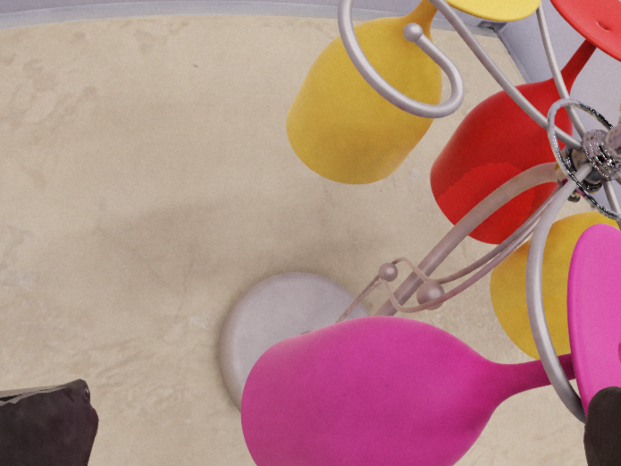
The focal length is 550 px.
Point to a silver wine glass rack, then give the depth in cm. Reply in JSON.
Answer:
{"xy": [256, 325], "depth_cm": 43.7}

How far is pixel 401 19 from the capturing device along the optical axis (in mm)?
257

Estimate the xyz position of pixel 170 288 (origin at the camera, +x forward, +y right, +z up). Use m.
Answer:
(0.446, -0.117, -0.045)

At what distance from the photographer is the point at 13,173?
432mm

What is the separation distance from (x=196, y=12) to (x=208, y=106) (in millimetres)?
164

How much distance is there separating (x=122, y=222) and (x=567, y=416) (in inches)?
20.63

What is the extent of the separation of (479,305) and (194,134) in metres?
0.35

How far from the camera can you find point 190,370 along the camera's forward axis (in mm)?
421

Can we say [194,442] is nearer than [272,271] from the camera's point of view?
Yes

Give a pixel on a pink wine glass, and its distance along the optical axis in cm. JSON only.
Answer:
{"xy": [306, 397], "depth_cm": 20.0}

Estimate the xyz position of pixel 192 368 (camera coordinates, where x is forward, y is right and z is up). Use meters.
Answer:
(0.423, -0.095, -0.108)

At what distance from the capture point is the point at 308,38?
0.66m

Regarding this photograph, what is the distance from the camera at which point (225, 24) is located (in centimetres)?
61.1

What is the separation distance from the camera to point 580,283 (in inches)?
4.80

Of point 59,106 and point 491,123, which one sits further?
point 59,106

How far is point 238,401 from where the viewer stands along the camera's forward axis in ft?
1.36

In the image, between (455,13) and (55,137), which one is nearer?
(455,13)

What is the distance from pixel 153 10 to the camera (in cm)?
59.9

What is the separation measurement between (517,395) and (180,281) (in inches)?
14.69
